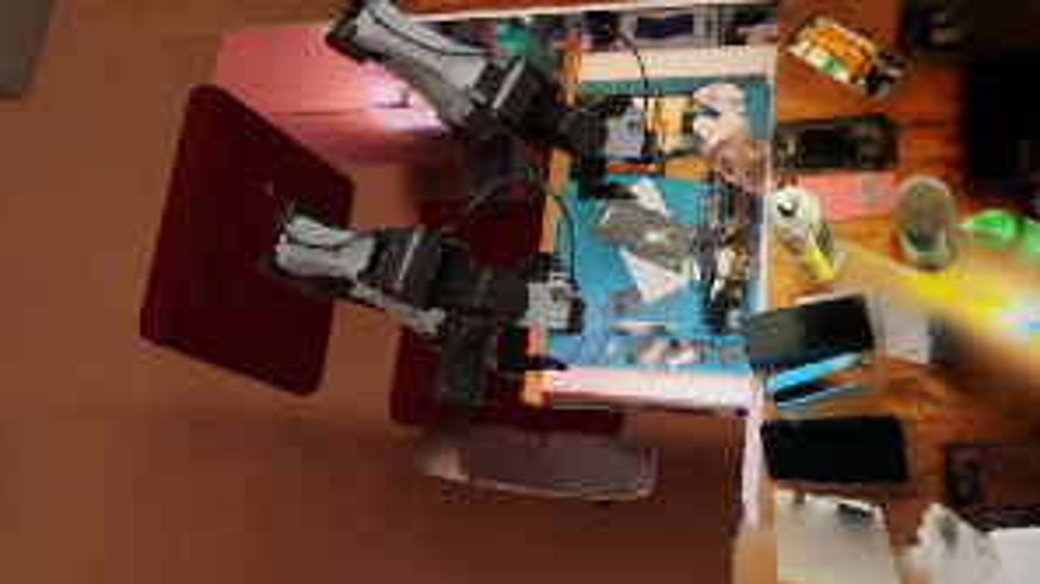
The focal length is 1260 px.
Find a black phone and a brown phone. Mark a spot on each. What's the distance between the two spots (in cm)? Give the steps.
Black phone: at (852, 323), depth ≈ 165.5 cm
Brown phone: at (978, 463), depth ≈ 155.4 cm
Offset across the image ≈ 21.4 cm
Depth offset = 165.5 − 155.4 = 10.1 cm
Total distance = √(offset across the image² + depth offset²) = √(21.4² + 10.1²) = 23.7 cm
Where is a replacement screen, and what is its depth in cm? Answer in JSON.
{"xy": [667, 243], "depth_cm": 187.1}
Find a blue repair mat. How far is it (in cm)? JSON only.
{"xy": [597, 264], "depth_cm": 190.8}
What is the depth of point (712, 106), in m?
1.920
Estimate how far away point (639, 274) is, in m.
1.878
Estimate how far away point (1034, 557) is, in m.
1.508
